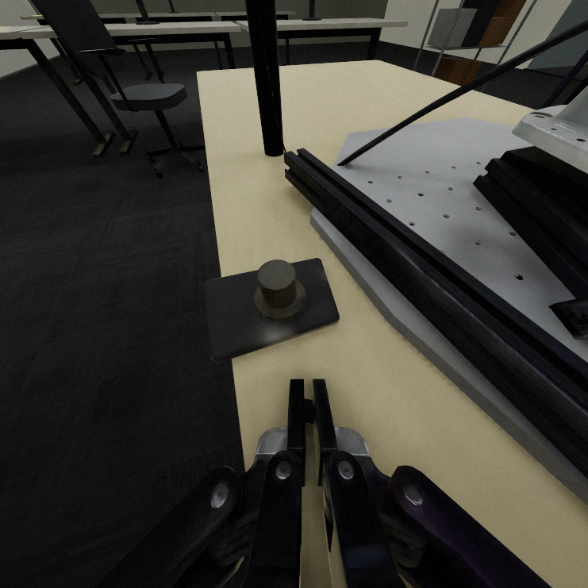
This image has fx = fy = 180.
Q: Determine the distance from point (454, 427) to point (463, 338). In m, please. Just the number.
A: 0.050
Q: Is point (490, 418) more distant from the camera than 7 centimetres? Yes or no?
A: Yes
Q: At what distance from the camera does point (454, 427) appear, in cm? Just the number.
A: 9.6
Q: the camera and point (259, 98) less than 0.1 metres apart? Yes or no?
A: No
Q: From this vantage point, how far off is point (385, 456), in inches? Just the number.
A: 3.6
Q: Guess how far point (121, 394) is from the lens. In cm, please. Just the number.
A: 74.7
